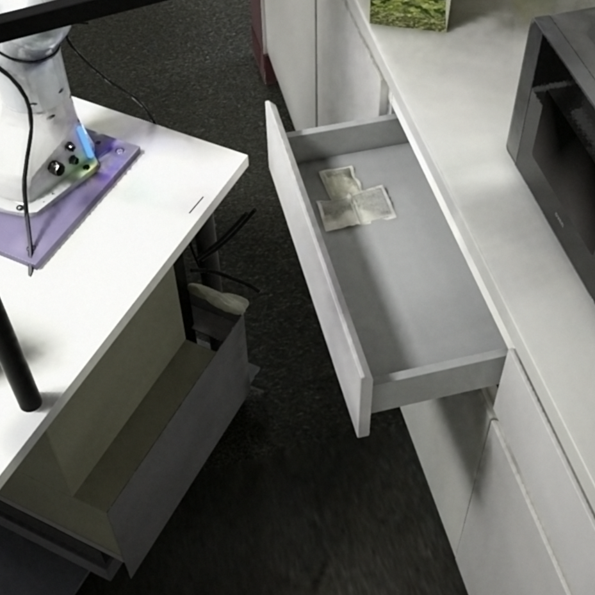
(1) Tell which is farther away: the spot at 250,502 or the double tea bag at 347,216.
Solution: spot at 250,502
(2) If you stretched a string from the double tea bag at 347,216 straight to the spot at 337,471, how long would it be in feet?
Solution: 2.4
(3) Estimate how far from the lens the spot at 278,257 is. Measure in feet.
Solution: 8.3
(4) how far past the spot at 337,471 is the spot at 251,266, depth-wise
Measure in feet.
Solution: 1.2
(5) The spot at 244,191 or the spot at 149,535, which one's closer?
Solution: spot at 149,535
